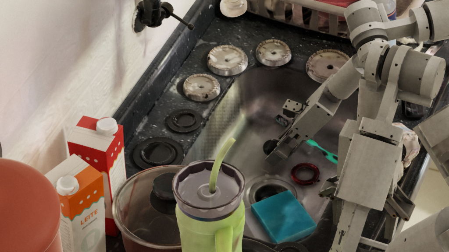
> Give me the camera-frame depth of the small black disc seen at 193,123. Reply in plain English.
The small black disc seen at 193,123 is at a depth of 8.0 ft.
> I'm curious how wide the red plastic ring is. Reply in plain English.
Edge to edge, the red plastic ring spans 0.2 ft.
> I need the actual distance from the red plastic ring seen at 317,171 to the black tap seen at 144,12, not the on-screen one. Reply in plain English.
The Euclidean distance from the red plastic ring seen at 317,171 to the black tap seen at 144,12 measures 1.6 ft.
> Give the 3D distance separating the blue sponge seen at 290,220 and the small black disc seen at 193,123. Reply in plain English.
The straight-line distance between the blue sponge seen at 290,220 and the small black disc seen at 193,123 is 0.8 ft.
